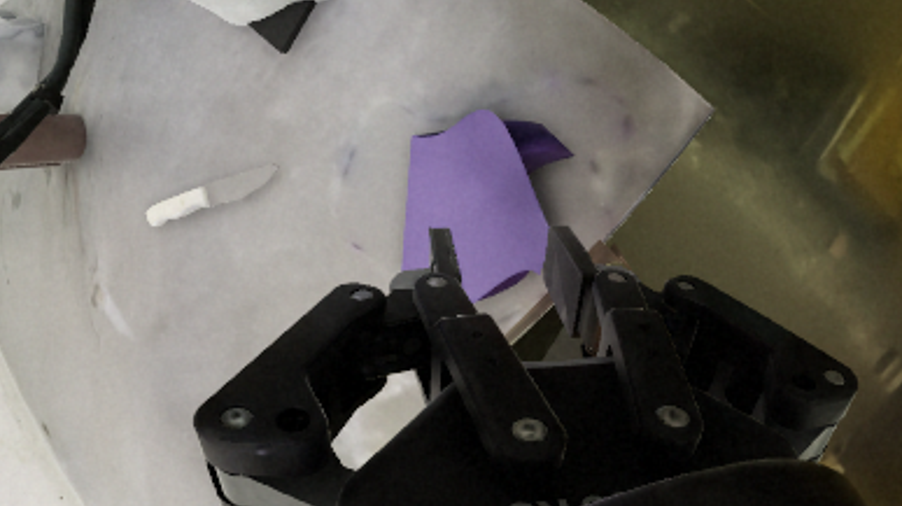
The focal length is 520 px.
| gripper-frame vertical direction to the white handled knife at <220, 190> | Down. |
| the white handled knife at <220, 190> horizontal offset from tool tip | Left 18.2 cm. |
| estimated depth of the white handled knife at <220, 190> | 40.8 cm. |
